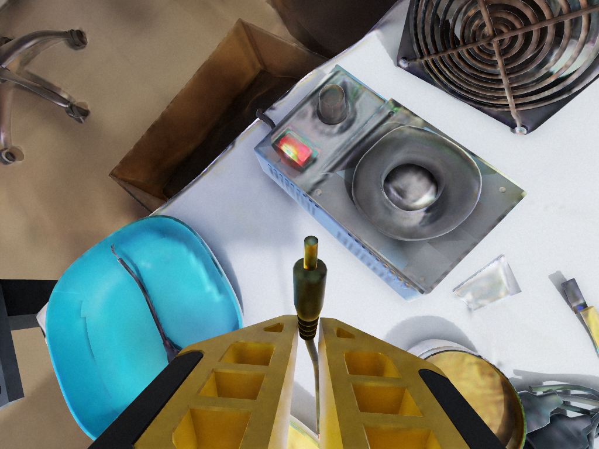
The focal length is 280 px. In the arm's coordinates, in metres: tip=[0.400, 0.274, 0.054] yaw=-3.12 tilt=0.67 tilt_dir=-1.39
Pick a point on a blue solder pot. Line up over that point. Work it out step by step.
Blue solder pot: pixel (377, 160)
Where the gripper would land: (328, 304)
Gap right in the picture ≈ 0.029 m
Gap up in the picture ≈ 0.089 m
Picture right, in the arm's axes = (cos(yaw), sin(yaw)) = (cos(-3.12), sin(-3.12)) = (-1.000, -0.022)
Picture up, in the arm's axes = (-sin(yaw), cos(yaw)) = (0.022, -1.000)
Move = gap right × picture right + gap up × picture up = 0.029 × (-1.000, -0.022) + 0.089 × (0.022, -1.000) = (-0.027, -0.090) m
New position = tip + move = (0.400, 0.274) + (-0.027, -0.090) = (0.373, 0.184) m
Distance to move = √((-0.027)² + (-0.090)²) = 0.094 m
Lined up before the move (within 0.02 m)? 0.094 ≥ 0.02, so no
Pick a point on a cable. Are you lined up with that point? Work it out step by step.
Cable: pixel (166, 342)
Where the gripper would land: (328, 304)
Gap right in the picture ≈ -0.125 m
Gap up in the picture ≈ -0.036 m
Picture right, in the arm's axes = (cos(yaw), sin(yaw)) = (cos(-3.12), sin(-3.12)) = (-1.000, -0.022)
Picture up, in the arm's axes = (-sin(yaw), cos(yaw)) = (0.022, -1.000)
Move = gap right × picture right + gap up × picture up = -0.125 × (-1.000, -0.022) + (-0.036) × (0.022, -1.000) = (0.124, 0.039) m
New position = tip + move = (0.400, 0.274) + (0.124, 0.039) = (0.524, 0.313) m
Distance to move = √(0.124² + 0.039²) = 0.130 m
Lined up (within 0.02 m)? 0.130 ≥ 0.02, so no
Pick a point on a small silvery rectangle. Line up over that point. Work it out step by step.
Small silvery rectangle: pixel (502, 276)
Where the gripper would land: (328, 304)
Gap right in the picture ≈ 0.119 m
Gap up in the picture ≈ 0.026 m
Picture right, in the arm's axes = (cos(yaw), sin(yaw)) = (cos(-3.12), sin(-3.12)) = (-1.000, -0.022)
Picture up, in the arm's axes = (-sin(yaw), cos(yaw)) = (0.022, -1.000)
Move = gap right × picture right + gap up × picture up = 0.119 × (-1.000, -0.022) + 0.026 × (0.022, -1.000) = (-0.118, -0.029) m
New position = tip + move = (0.400, 0.274) + (-0.118, -0.029) = (0.282, 0.245) m
Distance to move = √((-0.118)² + (-0.029)²) = 0.122 m
Lined up before the move (within 0.02 m)? 0.122 ≥ 0.02, so no
